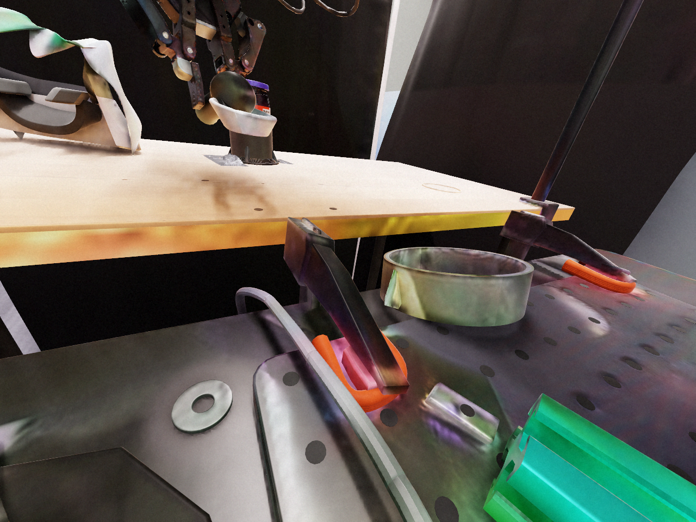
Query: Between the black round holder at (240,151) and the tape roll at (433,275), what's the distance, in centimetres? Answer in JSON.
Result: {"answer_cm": 48.6}
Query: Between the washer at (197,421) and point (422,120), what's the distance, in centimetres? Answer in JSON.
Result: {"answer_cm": 108.3}
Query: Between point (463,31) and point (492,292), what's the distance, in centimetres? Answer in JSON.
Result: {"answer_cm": 105.9}
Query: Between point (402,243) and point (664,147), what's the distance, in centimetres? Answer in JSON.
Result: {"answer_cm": 70.0}
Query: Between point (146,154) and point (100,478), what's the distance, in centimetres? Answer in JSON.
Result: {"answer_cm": 51.9}
